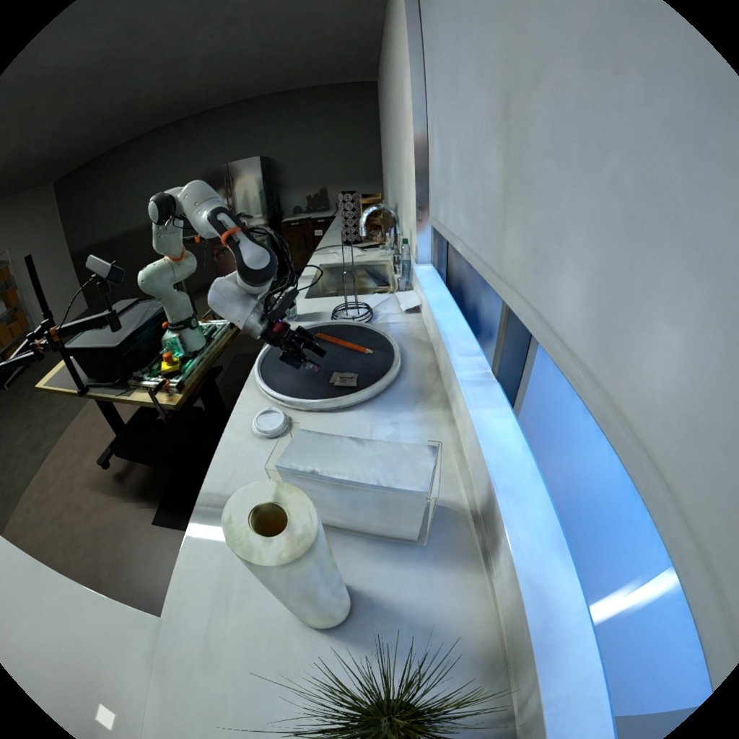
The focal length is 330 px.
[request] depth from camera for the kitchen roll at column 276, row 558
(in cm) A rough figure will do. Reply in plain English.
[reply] The kitchen roll at column 276, row 558 sits about 25 cm away.
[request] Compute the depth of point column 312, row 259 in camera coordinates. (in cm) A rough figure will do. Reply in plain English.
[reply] I'd say 201 cm.
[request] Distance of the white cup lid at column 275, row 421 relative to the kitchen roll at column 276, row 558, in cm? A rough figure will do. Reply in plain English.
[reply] Approximately 54 cm.
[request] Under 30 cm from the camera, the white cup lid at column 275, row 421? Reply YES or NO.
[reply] NO
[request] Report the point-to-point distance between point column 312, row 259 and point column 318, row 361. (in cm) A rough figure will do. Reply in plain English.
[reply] It's about 126 cm.
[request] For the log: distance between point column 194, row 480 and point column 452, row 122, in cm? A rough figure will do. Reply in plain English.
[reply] It's about 208 cm.
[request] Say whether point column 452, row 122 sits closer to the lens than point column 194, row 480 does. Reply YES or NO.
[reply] YES
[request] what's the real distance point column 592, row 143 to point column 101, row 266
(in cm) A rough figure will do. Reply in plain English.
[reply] Straight line: 77 cm.
